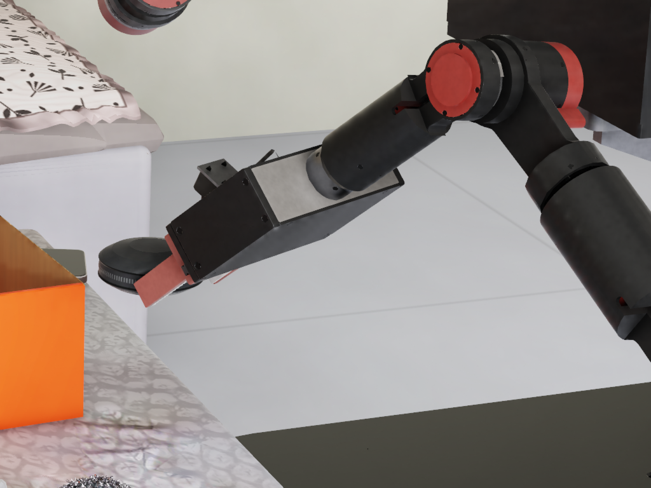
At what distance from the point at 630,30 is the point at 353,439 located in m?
0.574

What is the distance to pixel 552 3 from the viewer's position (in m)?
1.727

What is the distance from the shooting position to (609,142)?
67.88 inches

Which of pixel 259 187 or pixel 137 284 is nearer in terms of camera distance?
pixel 259 187

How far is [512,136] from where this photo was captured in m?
1.545

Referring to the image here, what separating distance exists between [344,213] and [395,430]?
480 mm

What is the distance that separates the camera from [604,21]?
5.453 feet

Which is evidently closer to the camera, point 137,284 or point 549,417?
point 137,284

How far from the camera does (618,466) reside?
80.83 inches

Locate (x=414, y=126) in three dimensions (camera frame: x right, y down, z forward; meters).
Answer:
(0.056, -0.074, 1.544)

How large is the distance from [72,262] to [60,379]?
1.101 feet

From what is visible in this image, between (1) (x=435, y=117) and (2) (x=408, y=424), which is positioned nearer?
(1) (x=435, y=117)

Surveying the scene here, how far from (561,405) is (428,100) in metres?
0.680

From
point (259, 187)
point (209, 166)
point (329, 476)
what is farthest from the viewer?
point (329, 476)

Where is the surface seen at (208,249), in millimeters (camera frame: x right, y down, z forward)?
(-77, 4, 1610)

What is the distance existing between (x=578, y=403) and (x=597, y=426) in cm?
5.0

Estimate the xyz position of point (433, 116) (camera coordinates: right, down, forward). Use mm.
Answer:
(68, -80, 1543)

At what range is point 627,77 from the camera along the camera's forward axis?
1.640 meters

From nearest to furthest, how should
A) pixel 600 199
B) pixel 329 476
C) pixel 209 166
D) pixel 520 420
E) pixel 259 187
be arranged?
pixel 600 199, pixel 259 187, pixel 209 166, pixel 329 476, pixel 520 420

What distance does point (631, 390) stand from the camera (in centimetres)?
221.4

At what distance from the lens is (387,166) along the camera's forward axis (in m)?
1.578

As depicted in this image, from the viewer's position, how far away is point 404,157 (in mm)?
1571

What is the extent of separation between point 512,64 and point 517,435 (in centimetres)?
63.8
